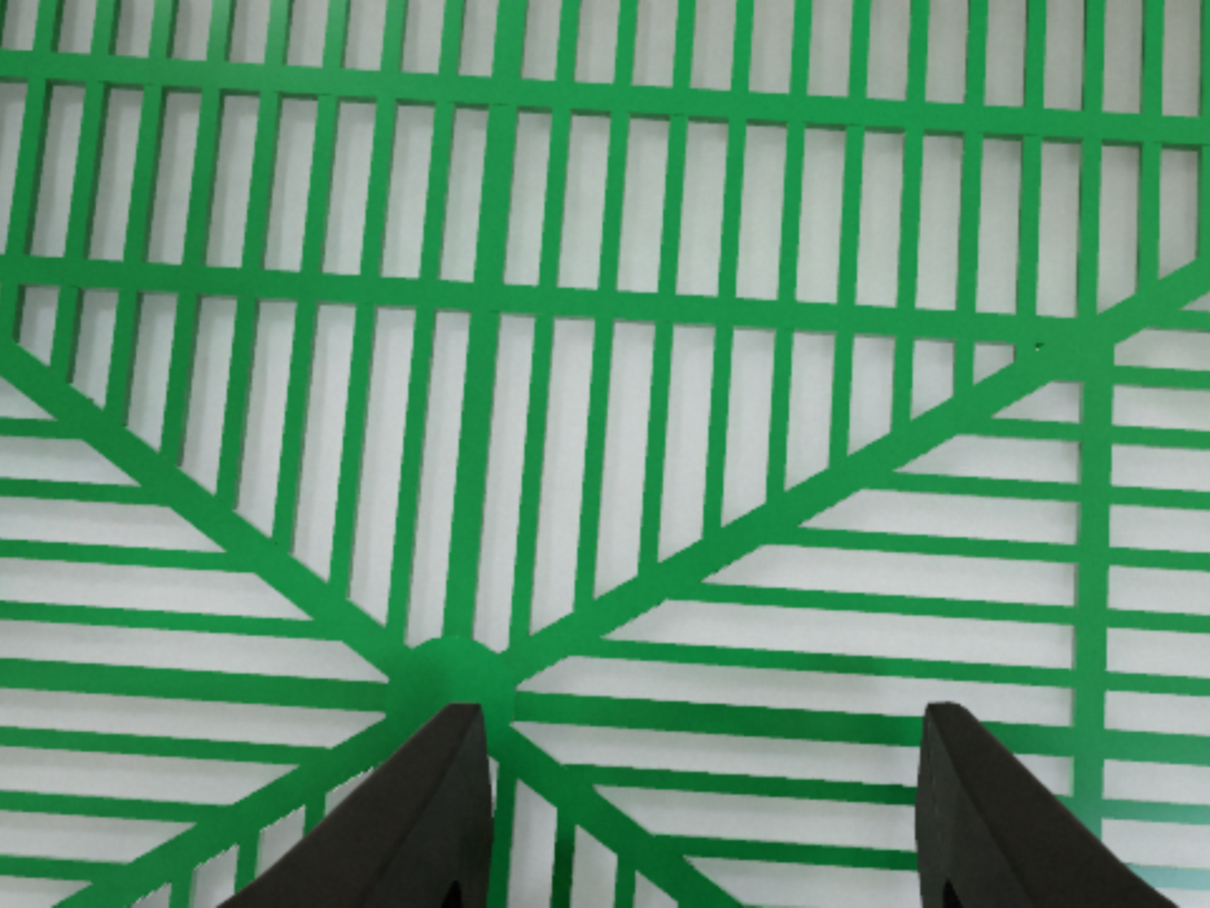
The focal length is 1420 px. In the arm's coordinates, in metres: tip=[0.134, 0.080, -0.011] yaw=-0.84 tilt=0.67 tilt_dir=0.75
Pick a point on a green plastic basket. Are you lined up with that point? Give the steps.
Green plastic basket: pixel (1087, 750)
Going straight down, the gripper lands at: (706, 748)
Offset right in the image ≈ 0.036 m
Offset up in the image ≈ 0.000 m
Image right, in the arm's axes = (cos(yaw), sin(yaw)) = (cos(-0.84), sin(-0.84)) = (0.667, -0.745)
Image up, in the arm's axes = (-sin(yaw), cos(yaw)) = (0.745, 0.667)
Move = offset right × image right + offset up × image up = 0.036 × (0.667, -0.745) + 0.000 × (0.745, 0.667) = (0.024, -0.027) m
Goal = tip + move = (0.134, 0.080) + (0.024, -0.027) = (0.158, 0.053) m
Length of the move = √(0.024² + (-0.027)²) = 0.036 m
Lined up (within 0.02 m)? 0.036 ≥ 0.02, so no
